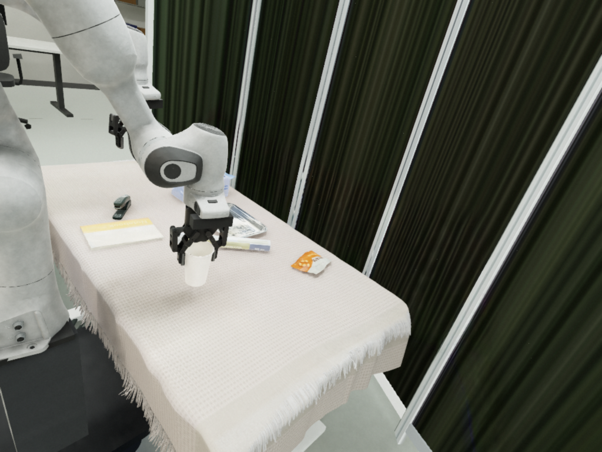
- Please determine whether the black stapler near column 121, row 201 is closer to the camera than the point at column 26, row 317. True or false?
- False
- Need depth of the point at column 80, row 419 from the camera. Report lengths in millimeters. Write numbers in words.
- Eight hundred eighty millimetres
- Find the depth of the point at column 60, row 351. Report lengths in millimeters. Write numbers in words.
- Seven hundred fifty-two millimetres
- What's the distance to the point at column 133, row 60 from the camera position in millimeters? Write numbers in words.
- Five hundred ninety millimetres
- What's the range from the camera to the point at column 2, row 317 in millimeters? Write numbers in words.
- Six hundred forty-eight millimetres
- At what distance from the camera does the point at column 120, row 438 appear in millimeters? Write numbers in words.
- One thousand one hundred fourteen millimetres
